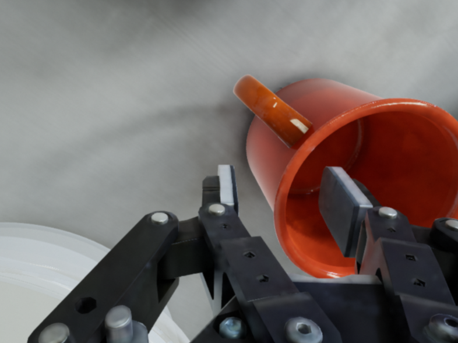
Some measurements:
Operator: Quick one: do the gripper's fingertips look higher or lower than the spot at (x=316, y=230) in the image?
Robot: higher
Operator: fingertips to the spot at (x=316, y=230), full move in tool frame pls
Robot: right 3.2 centimeters; down 4.5 centimeters; forward 3.0 centimeters
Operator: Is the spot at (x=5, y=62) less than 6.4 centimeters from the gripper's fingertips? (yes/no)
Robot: no
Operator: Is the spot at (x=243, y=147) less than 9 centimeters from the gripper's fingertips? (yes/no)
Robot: yes
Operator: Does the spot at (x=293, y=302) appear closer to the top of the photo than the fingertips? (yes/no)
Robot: no
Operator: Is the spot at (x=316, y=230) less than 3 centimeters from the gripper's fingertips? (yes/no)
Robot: no
